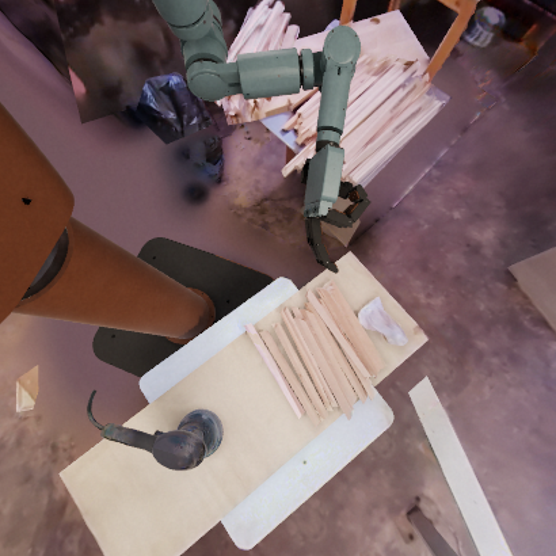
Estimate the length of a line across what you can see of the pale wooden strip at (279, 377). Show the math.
Actual size ≈ 27.9 cm
Endpoints: (247, 324), (302, 415)
Size in pixels = √((302 - 247)² + (415 - 324)²) = 106 px
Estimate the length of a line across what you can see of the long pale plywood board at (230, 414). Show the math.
Actual size ≈ 33.3 cm
Endpoints: (193, 371), (279, 469)
Size in pixels = √((279 - 193)² + (469 - 371)²) = 130 px
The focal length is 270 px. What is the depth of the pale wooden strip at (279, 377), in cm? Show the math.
Depth = focal length × actual size / size in pixels = 270 × 27.9 / 106 = 71.1 cm
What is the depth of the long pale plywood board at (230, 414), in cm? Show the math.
Depth = focal length × actual size / size in pixels = 270 × 33.3 / 130 = 69.2 cm
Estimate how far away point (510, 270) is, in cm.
122.4
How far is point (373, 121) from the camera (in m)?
0.806
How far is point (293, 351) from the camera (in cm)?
72.9
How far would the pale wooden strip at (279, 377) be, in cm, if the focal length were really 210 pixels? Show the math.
Depth = focal length × actual size / size in pixels = 210 × 27.9 / 106 = 55.3 cm
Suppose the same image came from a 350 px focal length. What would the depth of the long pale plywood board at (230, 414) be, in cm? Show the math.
Depth = focal length × actual size / size in pixels = 350 × 33.3 / 130 = 89.7 cm
